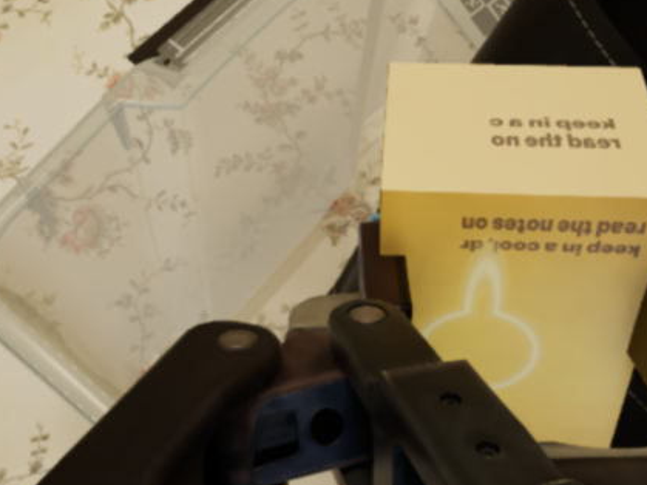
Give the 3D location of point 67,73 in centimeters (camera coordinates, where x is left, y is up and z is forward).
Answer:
(18.5, 12.2, 64.0)

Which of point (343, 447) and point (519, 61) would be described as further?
point (519, 61)

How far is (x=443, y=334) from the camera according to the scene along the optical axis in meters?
0.161

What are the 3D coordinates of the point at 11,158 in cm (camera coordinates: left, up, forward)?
(21.7, 5.8, 61.8)

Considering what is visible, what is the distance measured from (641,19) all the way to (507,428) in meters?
0.397

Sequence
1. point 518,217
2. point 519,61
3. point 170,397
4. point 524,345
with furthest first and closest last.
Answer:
point 519,61, point 524,345, point 518,217, point 170,397

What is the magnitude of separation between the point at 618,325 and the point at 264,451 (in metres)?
0.073

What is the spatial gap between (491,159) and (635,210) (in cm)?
2.4

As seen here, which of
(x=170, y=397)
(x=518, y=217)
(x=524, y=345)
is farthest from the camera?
(x=524, y=345)

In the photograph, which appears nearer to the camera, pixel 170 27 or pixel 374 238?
pixel 374 238

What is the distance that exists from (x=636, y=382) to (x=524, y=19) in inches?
6.82

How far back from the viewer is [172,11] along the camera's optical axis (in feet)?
2.191

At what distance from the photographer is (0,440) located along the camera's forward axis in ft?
1.814

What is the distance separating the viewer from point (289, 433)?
118mm

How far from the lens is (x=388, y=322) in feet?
0.397

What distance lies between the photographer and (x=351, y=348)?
0.375 ft

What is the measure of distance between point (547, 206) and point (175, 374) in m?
0.065

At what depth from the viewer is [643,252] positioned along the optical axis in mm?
143

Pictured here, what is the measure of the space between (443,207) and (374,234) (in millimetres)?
20

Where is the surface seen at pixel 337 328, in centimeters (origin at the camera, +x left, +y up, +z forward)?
(-0.2, -1.2, 12.0)

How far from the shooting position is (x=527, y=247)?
145mm

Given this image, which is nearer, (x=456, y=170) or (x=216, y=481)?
(x=216, y=481)

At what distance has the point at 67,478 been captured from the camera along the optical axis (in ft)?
0.300
